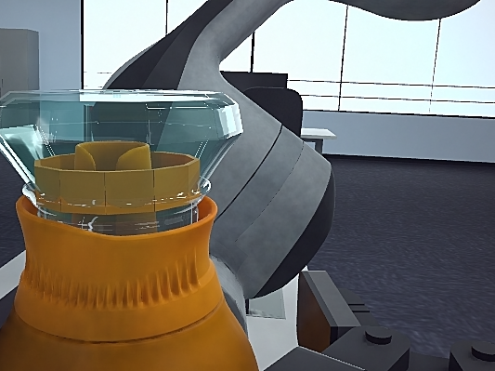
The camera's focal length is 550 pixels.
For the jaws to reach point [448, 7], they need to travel 19.7 centimeters to the right, 11.0 centimeters up and 26.6 centimeters forward.
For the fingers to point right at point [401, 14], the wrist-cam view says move up.
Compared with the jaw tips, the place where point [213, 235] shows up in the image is higher.
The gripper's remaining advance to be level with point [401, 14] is 28.2 centimeters.
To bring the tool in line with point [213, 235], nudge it right.
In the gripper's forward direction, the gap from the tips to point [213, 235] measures 19.7 centimeters.
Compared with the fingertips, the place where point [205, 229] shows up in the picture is higher.
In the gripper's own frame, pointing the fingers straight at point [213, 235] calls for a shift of 2.5 centimeters to the right and 4.2 centimeters down.
